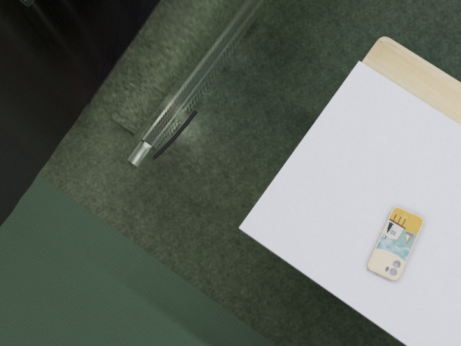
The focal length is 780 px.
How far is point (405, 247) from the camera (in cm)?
179.6
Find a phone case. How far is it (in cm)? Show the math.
Position in the image: (399, 234)
Edge pixels: (381, 275), (409, 211)
Size in pixels = sqrt((409 - 381)^2 + (275 - 211)^2) = 70 px
Actual size: about 16.5 cm
Distance = focal length * actual size / size in pixels = 780 * 16.5 / 70 = 183.9 cm
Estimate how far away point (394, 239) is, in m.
1.801
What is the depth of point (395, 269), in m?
1.790
